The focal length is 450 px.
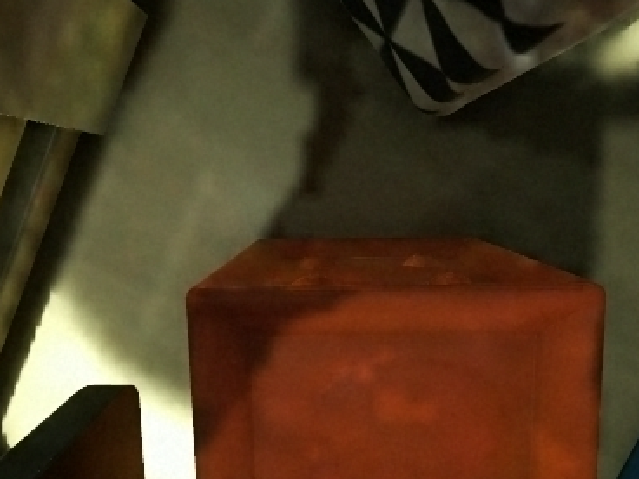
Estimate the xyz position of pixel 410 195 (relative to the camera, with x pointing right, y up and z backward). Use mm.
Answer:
(22, 11, -106)

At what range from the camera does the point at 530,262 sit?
0.236 feet

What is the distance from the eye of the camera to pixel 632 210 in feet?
0.34

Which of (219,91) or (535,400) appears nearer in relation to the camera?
(535,400)

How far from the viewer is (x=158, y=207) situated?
10.8 cm

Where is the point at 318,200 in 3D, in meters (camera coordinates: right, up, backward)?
(0.000, 0.009, -0.107)

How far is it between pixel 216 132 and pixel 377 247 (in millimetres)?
46

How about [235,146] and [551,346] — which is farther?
[235,146]

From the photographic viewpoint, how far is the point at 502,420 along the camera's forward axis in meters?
0.06

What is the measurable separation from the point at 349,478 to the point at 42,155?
9.1cm

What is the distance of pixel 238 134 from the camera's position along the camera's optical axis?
10.5cm

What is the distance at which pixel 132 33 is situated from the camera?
100 millimetres

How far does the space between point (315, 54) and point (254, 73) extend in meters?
0.01

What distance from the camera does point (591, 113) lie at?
0.335 feet

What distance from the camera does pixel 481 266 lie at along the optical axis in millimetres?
84

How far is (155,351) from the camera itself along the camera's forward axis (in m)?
0.11

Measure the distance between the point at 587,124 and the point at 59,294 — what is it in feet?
0.44

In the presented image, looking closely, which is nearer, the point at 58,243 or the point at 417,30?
the point at 417,30

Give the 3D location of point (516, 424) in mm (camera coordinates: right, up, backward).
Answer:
(27, -26, -61)

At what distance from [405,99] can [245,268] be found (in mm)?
56
